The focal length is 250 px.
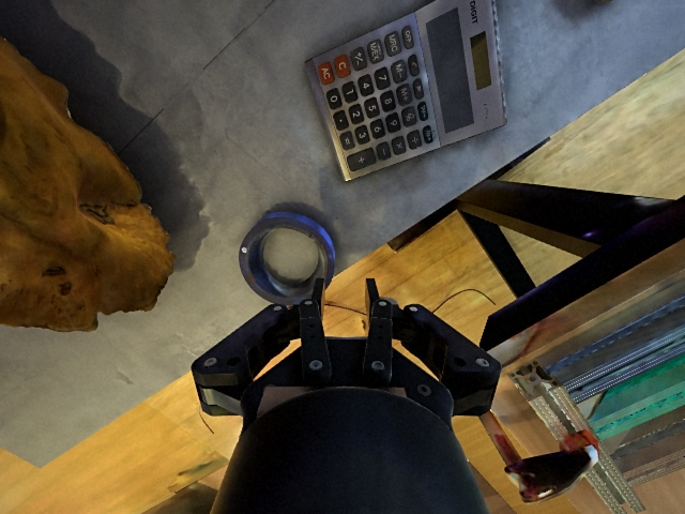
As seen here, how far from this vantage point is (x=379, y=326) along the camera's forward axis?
0.128 meters

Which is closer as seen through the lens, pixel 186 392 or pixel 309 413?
pixel 309 413

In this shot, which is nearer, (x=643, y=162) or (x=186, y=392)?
(x=643, y=162)

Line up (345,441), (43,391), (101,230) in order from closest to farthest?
(345,441) → (101,230) → (43,391)

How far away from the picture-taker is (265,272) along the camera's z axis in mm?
274

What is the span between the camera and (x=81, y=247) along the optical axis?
24.9 centimetres

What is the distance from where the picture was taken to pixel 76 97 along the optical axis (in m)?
0.218

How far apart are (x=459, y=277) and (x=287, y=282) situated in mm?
1026

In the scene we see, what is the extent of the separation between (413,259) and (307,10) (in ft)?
3.197

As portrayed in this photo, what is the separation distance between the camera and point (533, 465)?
0.276 metres

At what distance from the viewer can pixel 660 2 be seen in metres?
0.196

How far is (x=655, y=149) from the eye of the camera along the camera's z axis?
932 millimetres

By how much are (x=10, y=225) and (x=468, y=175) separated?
1.454ft

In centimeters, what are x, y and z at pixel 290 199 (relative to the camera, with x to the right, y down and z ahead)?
(-5.2, -5.8, 25.0)

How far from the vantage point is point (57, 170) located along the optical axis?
0.751ft

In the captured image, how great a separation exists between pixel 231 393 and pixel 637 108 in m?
1.466

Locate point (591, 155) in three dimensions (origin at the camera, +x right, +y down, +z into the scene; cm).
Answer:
(94.0, -38.2, 93.9)
